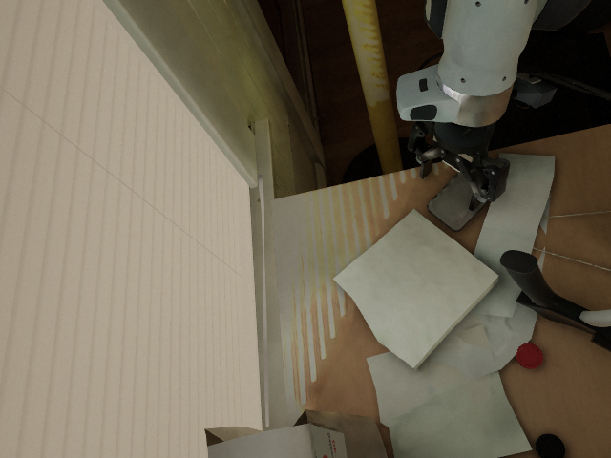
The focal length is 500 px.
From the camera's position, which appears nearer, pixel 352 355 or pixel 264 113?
pixel 352 355

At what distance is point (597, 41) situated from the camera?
1.47 m

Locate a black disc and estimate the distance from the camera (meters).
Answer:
[555, 448], 0.592 meters

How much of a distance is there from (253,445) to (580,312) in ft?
1.39

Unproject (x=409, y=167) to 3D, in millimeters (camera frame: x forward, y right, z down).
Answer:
(1558, 323, -192)

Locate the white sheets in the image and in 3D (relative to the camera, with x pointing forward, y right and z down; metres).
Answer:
(481, 414), at (0.626, 0.220, 0.232)

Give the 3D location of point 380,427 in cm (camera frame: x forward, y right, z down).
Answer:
(65.8, 9.9, 26.2)

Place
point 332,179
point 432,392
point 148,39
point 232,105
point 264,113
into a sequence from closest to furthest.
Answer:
point 148,39
point 432,392
point 232,105
point 264,113
point 332,179

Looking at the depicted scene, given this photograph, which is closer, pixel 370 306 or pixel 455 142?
pixel 455 142

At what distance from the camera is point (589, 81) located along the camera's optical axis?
1.41 m

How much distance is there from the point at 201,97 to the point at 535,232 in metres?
0.51

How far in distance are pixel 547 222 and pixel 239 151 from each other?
1.594 feet

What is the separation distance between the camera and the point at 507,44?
1.629 ft

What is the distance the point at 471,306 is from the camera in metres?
0.67

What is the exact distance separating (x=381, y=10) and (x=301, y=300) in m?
1.53

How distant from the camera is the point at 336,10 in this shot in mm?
1989

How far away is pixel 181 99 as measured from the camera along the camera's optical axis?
0.68m

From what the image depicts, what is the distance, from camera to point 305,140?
5.021 ft

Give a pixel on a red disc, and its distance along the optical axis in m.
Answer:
(524,353), 0.641 m

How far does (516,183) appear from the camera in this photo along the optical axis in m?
0.72
